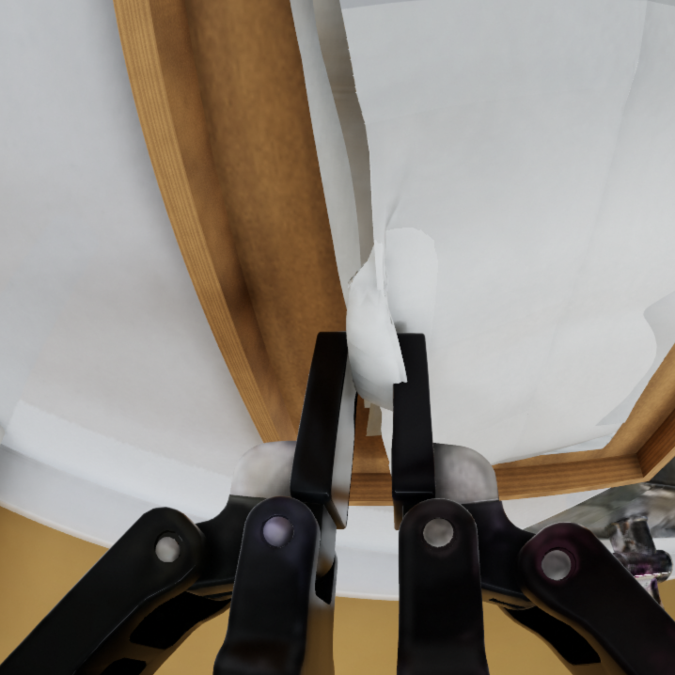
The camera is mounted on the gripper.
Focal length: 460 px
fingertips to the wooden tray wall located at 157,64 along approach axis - 2.0 cm
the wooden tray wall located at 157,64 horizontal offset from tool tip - left by 4.1 cm
